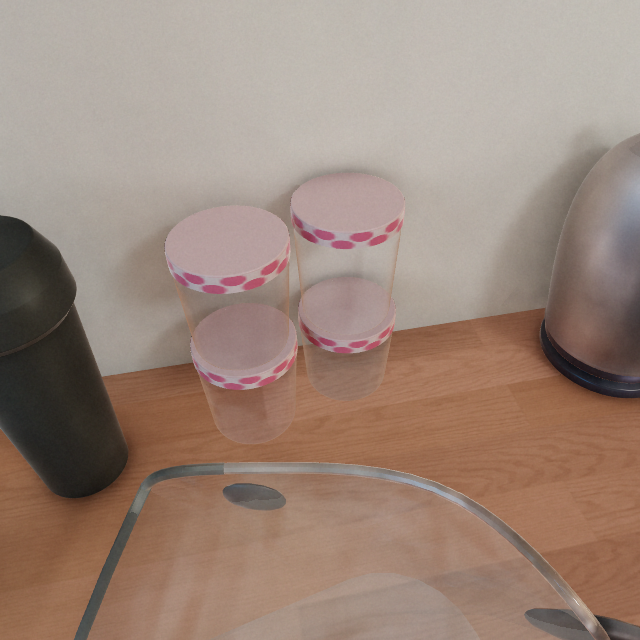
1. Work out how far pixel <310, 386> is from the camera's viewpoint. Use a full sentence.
The range from the camera to pixel <310, 386> is 529 mm.
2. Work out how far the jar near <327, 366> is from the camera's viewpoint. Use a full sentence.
The range from the camera to the jar near <327, 366> is 482 mm.
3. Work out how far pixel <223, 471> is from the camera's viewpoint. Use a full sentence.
The range from the camera to pixel <223, 471> is 341 mm.
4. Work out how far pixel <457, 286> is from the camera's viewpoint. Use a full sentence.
The range from the camera to pixel <457, 286> is 557 mm.
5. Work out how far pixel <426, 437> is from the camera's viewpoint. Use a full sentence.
The range from the camera to pixel <426, 437> is 484 mm.
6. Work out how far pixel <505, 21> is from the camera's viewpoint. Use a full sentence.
The range from the camera to pixel <505, 21> is 393 mm.
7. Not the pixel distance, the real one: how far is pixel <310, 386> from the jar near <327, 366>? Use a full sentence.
A string stretched from pixel <310, 386> to the jar near <327, 366> would measure 55 mm.
